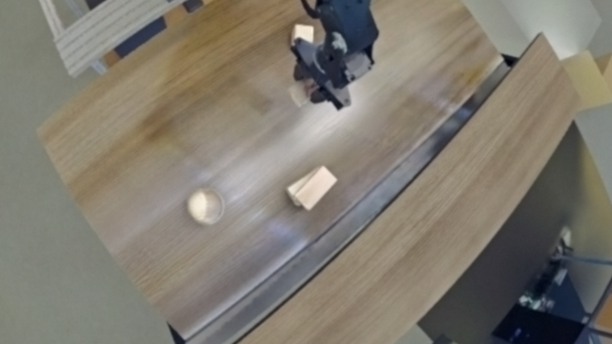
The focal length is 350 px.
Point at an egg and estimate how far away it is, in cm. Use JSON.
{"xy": [206, 207], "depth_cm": 39.5}
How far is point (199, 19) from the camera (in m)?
0.51
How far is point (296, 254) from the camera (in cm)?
49.2
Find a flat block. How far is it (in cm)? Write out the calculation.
Position in the image: (326, 179)
Edges: (300, 203), (330, 172)
Span in pixels = √((330 − 300)² + (203 − 172)²) = 43 px
Real span ≈ 6.0 cm
Distance from the camera = focal length × real span / span in pixels = 350 × 6.0 / 43 = 48.8 cm
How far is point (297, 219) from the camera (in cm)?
50.2
